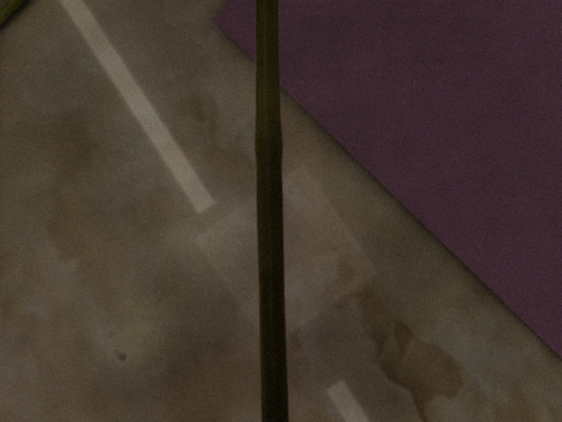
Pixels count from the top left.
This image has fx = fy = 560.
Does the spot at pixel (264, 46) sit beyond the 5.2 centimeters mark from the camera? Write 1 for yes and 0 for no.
1
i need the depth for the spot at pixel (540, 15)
~24.6 centimeters.
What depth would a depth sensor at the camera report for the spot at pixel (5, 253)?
~24.2 centimeters.
